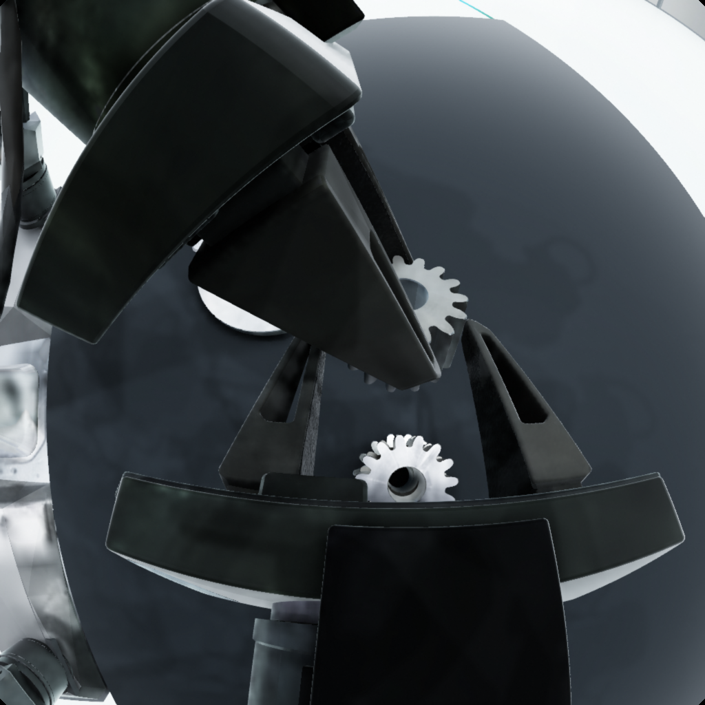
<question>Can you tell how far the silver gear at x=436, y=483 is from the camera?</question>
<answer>That's 12.6 centimeters.</answer>
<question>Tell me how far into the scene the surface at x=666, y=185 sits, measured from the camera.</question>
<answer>26.3 centimeters, roughly.</answer>
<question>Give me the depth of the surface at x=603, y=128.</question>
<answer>I'd say 29.6 centimeters.</answer>
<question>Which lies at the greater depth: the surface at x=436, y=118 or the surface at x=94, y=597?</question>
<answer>The surface at x=436, y=118 lies farther out.</answer>
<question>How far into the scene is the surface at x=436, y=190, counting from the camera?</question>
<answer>Estimated at 27.0 centimeters.</answer>
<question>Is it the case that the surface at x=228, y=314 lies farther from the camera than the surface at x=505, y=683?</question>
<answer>Yes.</answer>
